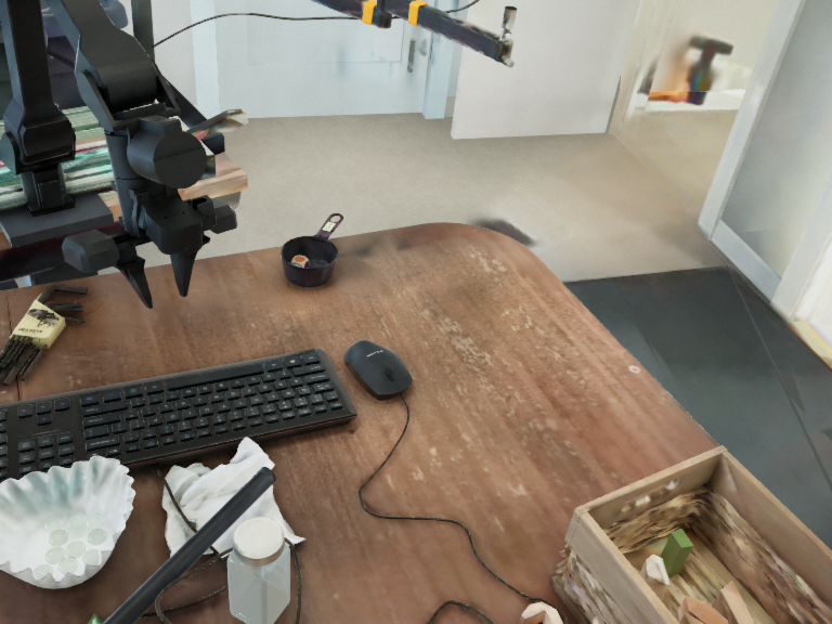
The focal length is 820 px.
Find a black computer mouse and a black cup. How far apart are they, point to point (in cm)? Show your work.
Black computer mouse: at (392, 378), depth ≈ 100.2 cm
Black cup: at (320, 269), depth ≈ 113.9 cm
Offset across the image ≈ 17.7 cm
Depth offset = 113.9 - 100.2 = 13.7 cm
Straight-line distance = sqrt(offset across the image^2 + depth offset^2) = sqrt(17.7^2 + 13.7^2) = 22.4 cm
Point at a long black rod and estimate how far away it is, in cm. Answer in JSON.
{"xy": [143, 600], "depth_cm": 70.8}
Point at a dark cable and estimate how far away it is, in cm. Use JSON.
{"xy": [215, 594], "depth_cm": 76.3}
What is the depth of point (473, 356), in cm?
108.2
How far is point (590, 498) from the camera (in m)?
0.911
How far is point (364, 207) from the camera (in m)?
2.793
